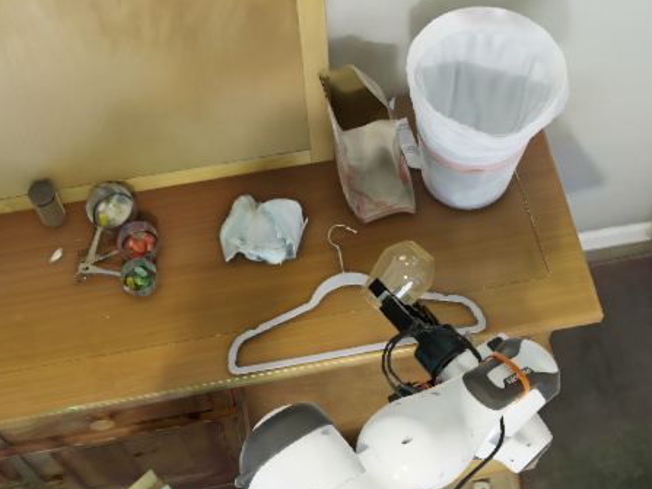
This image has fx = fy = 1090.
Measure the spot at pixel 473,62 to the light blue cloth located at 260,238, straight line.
0.47 m.
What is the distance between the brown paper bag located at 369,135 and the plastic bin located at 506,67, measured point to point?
0.28 m.
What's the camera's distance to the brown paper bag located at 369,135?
1.72 m.
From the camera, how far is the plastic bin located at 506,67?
1.81 m.
